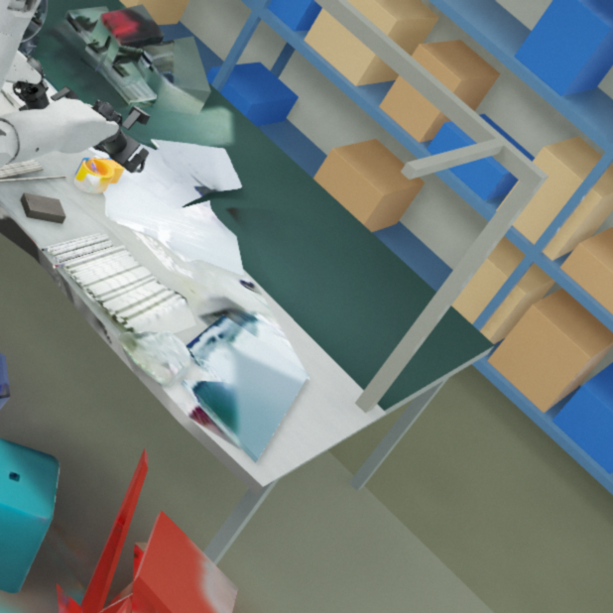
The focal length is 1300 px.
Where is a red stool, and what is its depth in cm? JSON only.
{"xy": [168, 559], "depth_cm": 302.6}
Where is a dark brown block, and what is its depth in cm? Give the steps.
Location: (37, 209)
Edges: (22, 204), (64, 212)
Apparent span = √((64 − 22)² + (212 − 204)²) = 43 px
Physical span ≈ 10.6 cm
Distance = focal length × physical span / apparent span = 1300 × 10.6 / 43 = 320.5 cm
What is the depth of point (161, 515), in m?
3.121
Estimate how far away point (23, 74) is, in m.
3.102
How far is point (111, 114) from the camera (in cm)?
296.1
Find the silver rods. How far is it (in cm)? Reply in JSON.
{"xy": [116, 271], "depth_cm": 323.6}
